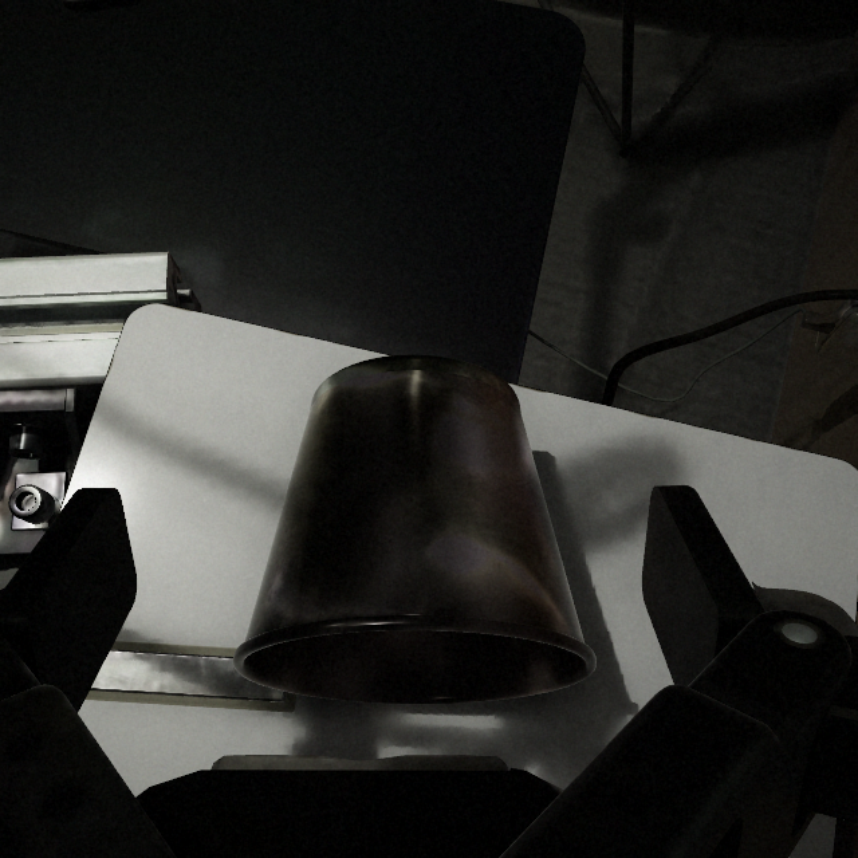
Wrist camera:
Input: How far forward is the dark cup, measured from the fingertips along where the gripper points?
Output: 1.0cm.
Input: Does the extended centerline of the gripper come within 5cm of the spot at pixel (464,247)? (Y/N)
Output: Y.
Input: Determine whether the spot at pixel (115,307) is within 8cm of the end-effector fingertips. (Y/N)
Output: N.
Input: Quick sanity check: is the spot at pixel (161,314) closer than 5cm to the end effector tips? (Y/N)
Output: N.
Input: how much further forward from the jaw tips to the spot at pixel (464,247)
Output: 16.7cm.
